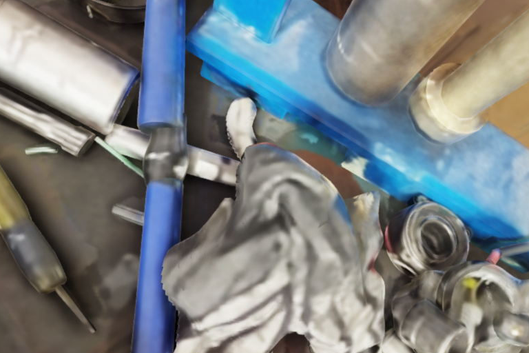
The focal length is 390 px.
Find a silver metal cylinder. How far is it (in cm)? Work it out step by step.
Position in the image: (111, 84)
Opposite edges: (23, 92), (62, 24)
Size in pixels = sqrt((62 - 23)**2 + (92 - 24)**2) = 78 px
Actual size ~ 4.0 cm
Distance = focal length * actual size / size in pixels = 390 * 4.0 / 78 = 20.0 cm
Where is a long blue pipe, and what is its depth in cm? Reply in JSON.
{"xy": [153, 306], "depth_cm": 18.0}
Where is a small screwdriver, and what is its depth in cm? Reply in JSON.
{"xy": [5, 220], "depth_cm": 17.6}
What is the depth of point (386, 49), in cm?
20.0
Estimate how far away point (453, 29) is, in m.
0.18
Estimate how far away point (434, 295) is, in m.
0.23
